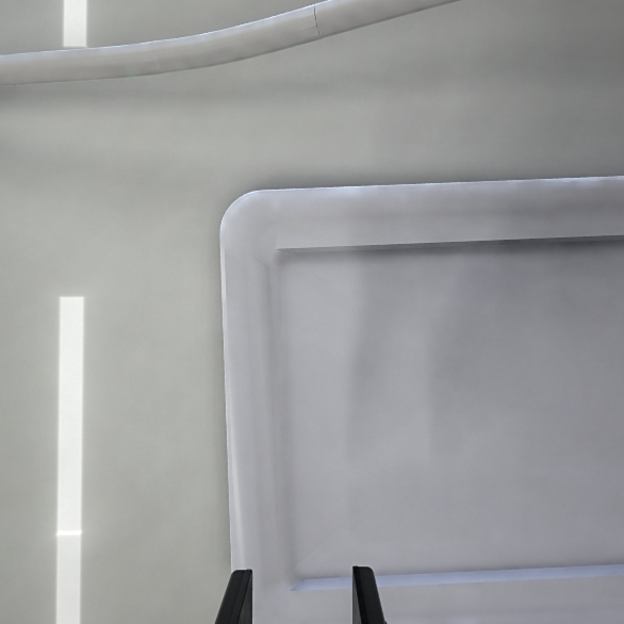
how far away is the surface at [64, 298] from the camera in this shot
7.7 inches

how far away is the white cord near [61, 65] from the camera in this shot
6.1 inches

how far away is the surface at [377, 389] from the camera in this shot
7.4 inches

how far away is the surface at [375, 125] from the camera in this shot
7.6 inches

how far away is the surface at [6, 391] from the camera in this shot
7.7 inches

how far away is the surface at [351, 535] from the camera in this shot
7.4 inches

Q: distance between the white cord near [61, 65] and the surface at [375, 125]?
5.3 inches

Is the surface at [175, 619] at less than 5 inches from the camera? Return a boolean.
false

